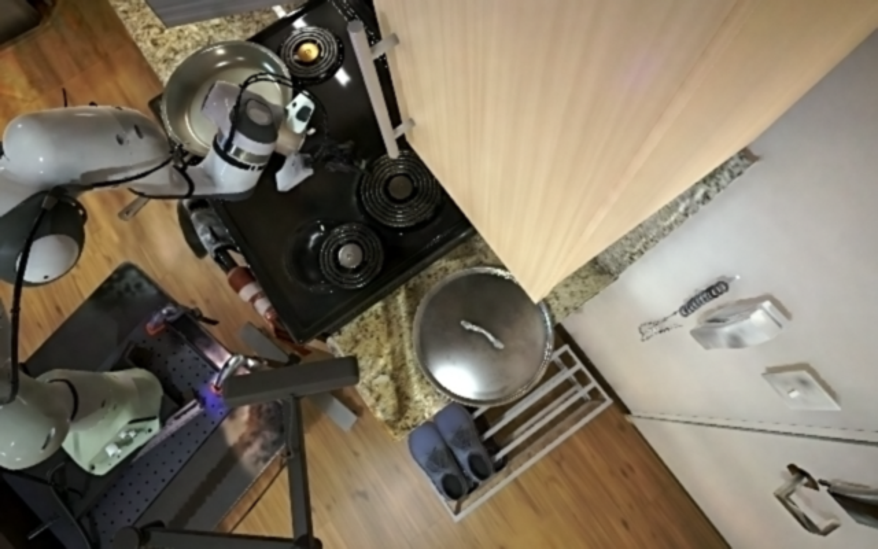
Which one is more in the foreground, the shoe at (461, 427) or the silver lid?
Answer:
The silver lid.
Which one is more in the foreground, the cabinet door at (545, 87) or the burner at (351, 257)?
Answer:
The cabinet door.
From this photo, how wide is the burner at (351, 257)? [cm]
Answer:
15.0 cm.
